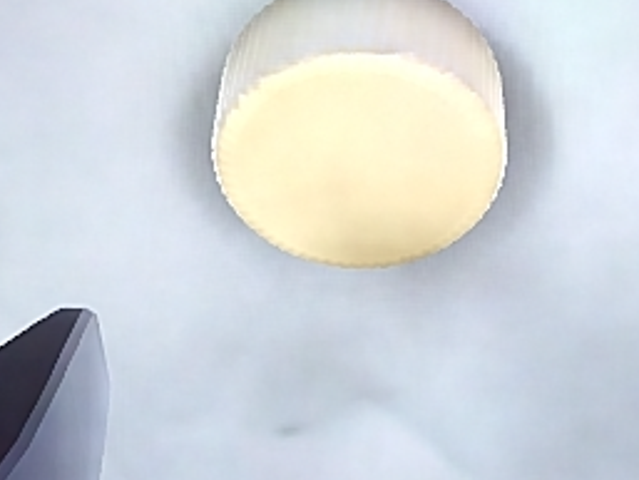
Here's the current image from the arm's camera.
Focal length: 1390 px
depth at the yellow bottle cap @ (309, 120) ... 14 centimeters
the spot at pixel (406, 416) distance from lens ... 19 centimeters
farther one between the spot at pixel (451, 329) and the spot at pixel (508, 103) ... the spot at pixel (451, 329)
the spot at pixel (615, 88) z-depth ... 15 centimeters
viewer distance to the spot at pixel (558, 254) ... 17 centimeters
